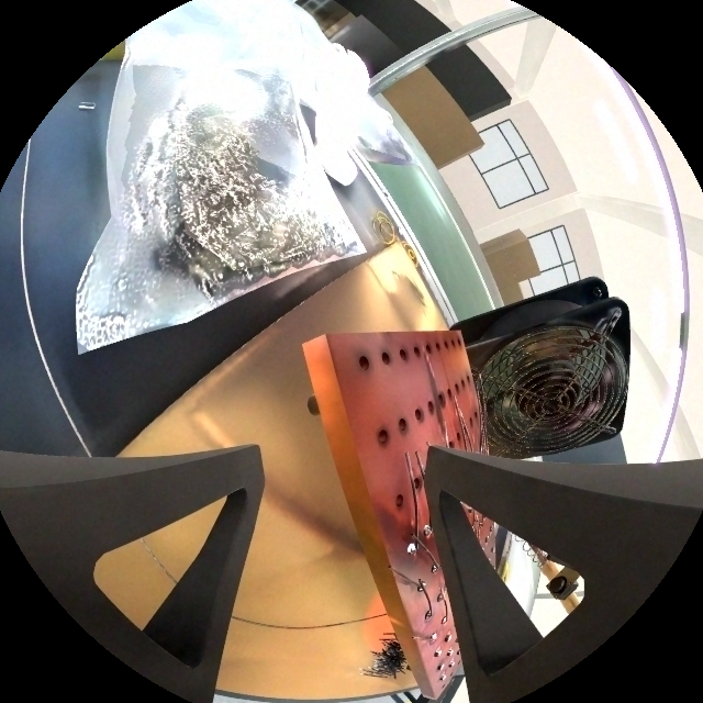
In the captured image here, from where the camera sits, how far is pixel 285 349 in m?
0.127

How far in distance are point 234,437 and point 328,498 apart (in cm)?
5.9

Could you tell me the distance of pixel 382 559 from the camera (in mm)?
87

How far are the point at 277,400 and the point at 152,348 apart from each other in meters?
0.060

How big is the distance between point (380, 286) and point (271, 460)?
156mm

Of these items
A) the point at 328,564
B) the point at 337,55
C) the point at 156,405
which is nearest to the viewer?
the point at 156,405

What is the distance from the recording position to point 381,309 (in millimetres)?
202

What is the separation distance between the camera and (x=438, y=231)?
0.478 metres

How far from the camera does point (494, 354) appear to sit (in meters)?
0.238

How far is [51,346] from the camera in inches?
2.06

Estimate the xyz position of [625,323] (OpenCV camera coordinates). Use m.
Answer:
(0.259, -0.026, 0.154)

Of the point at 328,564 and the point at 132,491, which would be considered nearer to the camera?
the point at 132,491

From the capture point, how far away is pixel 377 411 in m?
0.101

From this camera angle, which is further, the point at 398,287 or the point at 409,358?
the point at 398,287

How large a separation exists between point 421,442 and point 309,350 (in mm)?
70

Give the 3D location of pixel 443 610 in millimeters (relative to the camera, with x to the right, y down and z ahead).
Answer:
(58, 165, 104)

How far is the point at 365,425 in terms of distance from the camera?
9.5 centimetres
